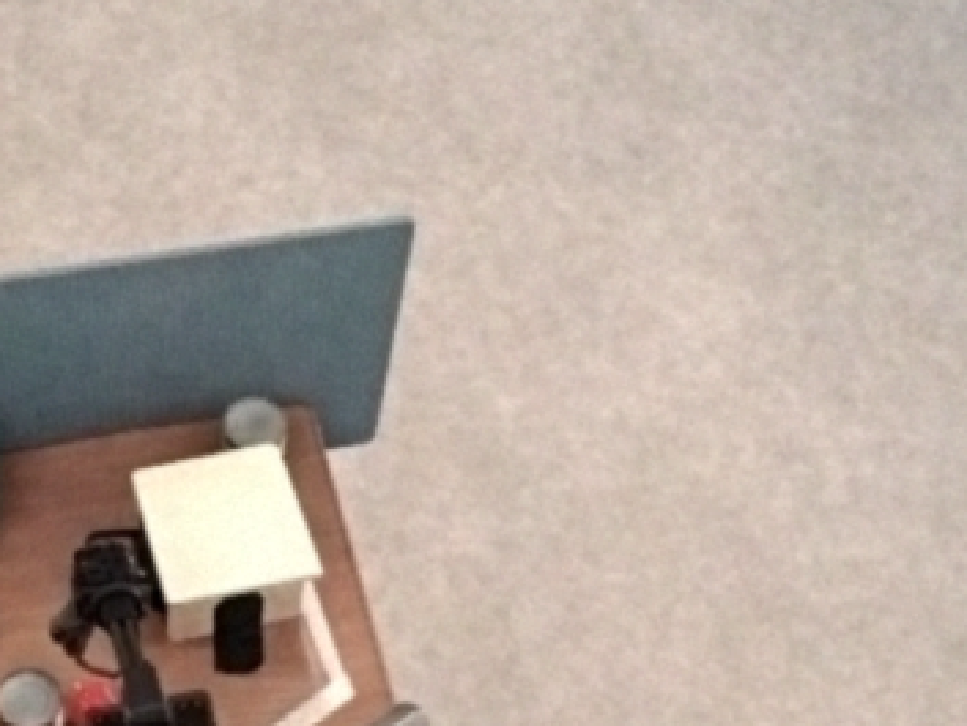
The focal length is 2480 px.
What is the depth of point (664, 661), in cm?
318.6
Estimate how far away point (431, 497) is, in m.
3.27
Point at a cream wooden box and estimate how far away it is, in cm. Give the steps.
Position in the image: (250, 554)
Edges: (204, 457), (262, 665)
Size in pixels = √((262 − 204)² + (665 − 457)²) = 216 px
Actual size ≈ 20.8 cm
Distance = focal length × actual size / size in pixels = 2480 × 20.8 / 216 = 238.8 cm
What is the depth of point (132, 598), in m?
2.11
